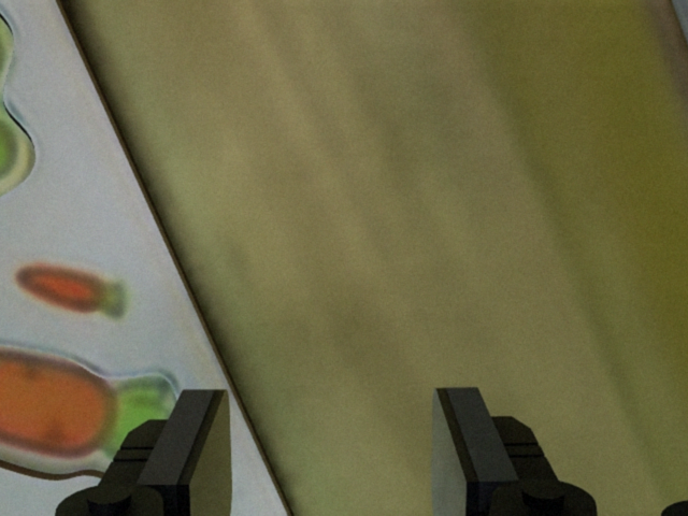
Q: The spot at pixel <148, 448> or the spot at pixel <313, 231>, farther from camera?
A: the spot at pixel <313, 231>
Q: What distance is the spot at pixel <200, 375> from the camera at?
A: 0.229 m
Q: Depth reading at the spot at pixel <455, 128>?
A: 0.225 m
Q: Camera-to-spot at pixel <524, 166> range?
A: 0.227 m
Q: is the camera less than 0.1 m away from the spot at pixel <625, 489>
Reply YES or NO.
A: NO
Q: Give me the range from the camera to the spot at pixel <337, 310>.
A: 0.234 m
